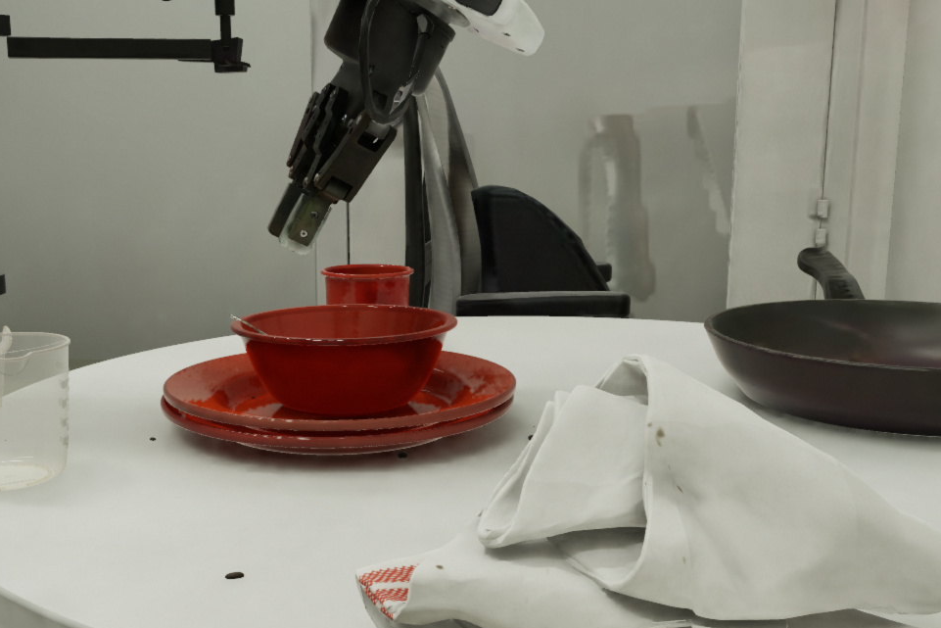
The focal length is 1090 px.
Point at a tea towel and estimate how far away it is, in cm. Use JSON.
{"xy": [569, 542], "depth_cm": 41.9}
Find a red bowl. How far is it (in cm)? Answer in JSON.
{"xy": [396, 350], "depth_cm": 74.5}
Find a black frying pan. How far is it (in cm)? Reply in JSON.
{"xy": [805, 345], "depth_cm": 100.3}
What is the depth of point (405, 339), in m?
0.74
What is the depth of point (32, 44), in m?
1.36
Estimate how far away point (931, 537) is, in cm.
41.8
